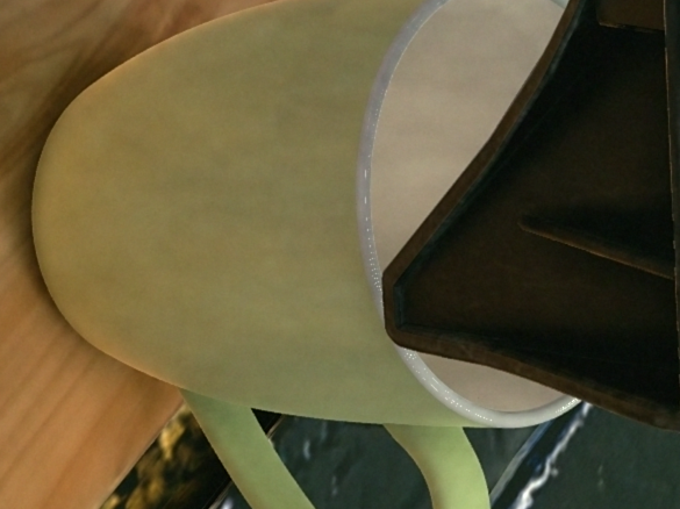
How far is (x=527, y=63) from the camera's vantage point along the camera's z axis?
564 mm

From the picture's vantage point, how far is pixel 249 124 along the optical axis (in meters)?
0.523

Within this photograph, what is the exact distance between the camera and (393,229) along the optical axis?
0.599 m

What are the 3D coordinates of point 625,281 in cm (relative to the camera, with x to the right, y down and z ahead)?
(4.3, 0.4, 44.8)

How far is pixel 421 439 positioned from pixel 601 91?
0.115 meters

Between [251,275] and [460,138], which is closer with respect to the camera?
[251,275]

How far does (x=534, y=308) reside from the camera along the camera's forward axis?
1.518 feet

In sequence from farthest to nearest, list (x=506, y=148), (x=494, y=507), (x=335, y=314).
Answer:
(x=494, y=507)
(x=335, y=314)
(x=506, y=148)

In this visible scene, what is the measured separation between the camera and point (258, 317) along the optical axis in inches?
20.72

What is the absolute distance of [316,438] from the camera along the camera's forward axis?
2.079 feet

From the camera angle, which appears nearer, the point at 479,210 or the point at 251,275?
the point at 479,210

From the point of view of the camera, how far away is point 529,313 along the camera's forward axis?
0.464 metres

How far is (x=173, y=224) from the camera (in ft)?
1.755

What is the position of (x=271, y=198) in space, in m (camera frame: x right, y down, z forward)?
(-0.012, -0.010, 0.516)

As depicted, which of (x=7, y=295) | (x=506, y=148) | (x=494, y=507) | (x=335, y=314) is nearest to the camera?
(x=506, y=148)

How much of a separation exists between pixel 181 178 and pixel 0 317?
0.062m

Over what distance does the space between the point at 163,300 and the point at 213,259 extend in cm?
1.9

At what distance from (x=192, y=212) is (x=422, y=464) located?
0.204ft

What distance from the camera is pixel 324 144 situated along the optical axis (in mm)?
508

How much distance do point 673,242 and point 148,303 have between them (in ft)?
0.469

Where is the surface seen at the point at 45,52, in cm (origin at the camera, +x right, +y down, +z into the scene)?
(-5.8, -4.0, 58.6)

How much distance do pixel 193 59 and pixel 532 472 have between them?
0.173 m

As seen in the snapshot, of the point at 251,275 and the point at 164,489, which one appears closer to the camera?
the point at 251,275
